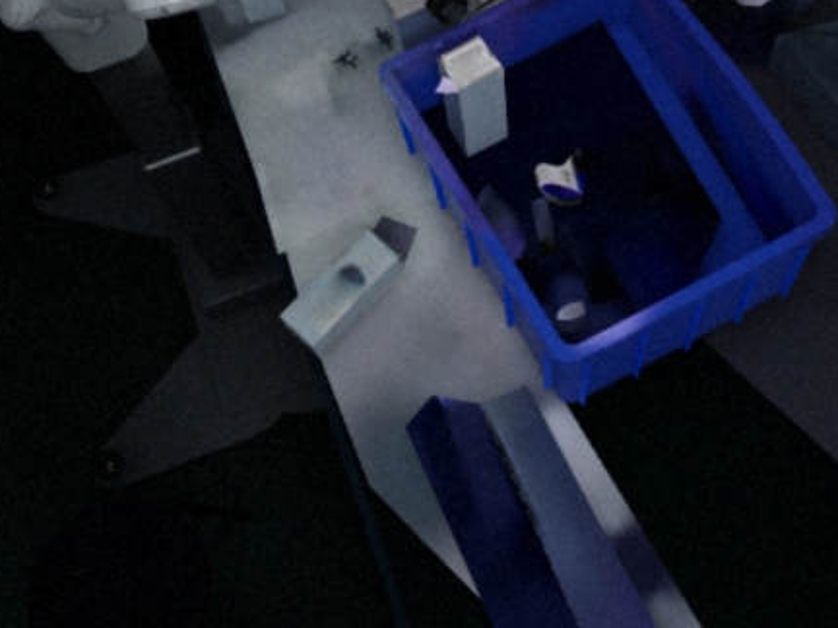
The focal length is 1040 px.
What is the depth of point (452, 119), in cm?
159.2
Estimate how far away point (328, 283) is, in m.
1.527
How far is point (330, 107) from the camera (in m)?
1.756
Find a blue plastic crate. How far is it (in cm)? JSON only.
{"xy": [774, 198], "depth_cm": 146.1}
